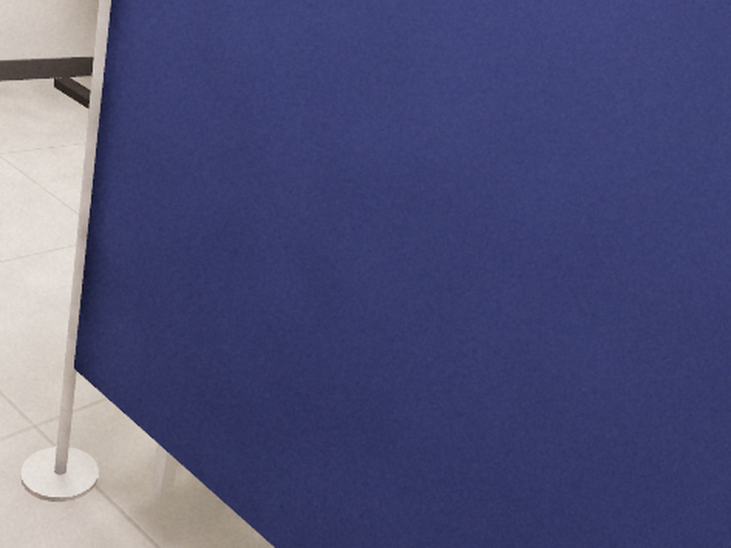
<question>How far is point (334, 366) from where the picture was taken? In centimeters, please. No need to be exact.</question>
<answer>I'd estimate 112 cm.</answer>
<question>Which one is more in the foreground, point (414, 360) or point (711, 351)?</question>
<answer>Point (711, 351) is nearer the lens.</answer>
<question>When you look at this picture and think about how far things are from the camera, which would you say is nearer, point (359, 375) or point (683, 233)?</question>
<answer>It's point (683, 233).</answer>
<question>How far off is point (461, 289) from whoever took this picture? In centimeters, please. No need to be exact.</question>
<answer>It's 97 cm away.</answer>
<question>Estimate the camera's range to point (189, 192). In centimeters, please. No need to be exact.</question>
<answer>Maybe 123 cm.</answer>
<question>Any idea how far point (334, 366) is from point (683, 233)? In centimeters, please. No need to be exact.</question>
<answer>Just about 49 cm.</answer>
